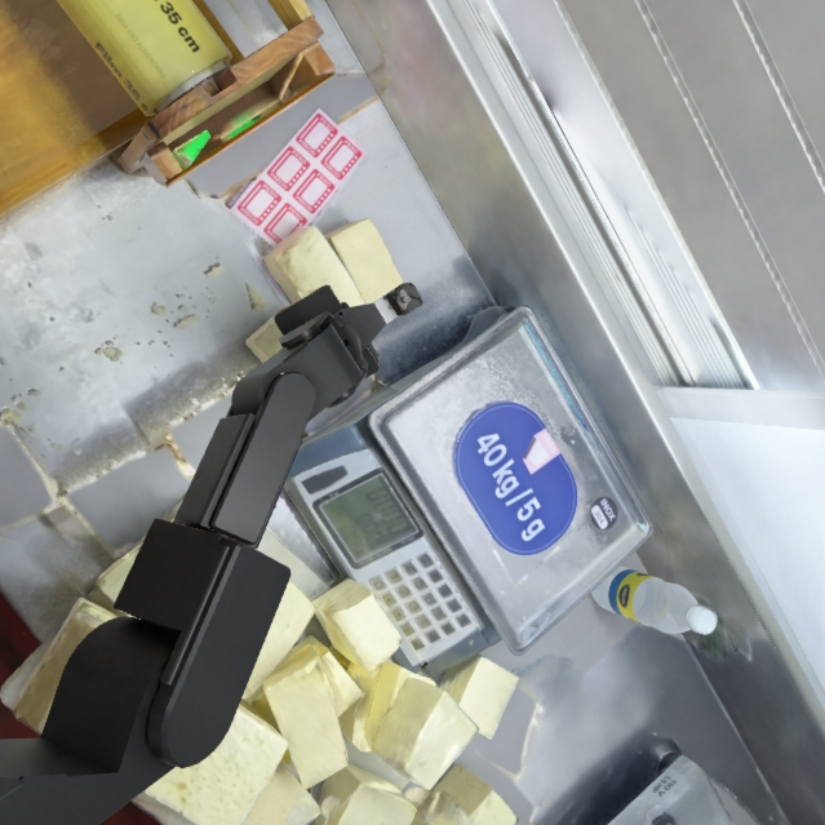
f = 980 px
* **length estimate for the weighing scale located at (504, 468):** 34.3 centimeters
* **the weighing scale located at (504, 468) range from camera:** 115.1 centimeters
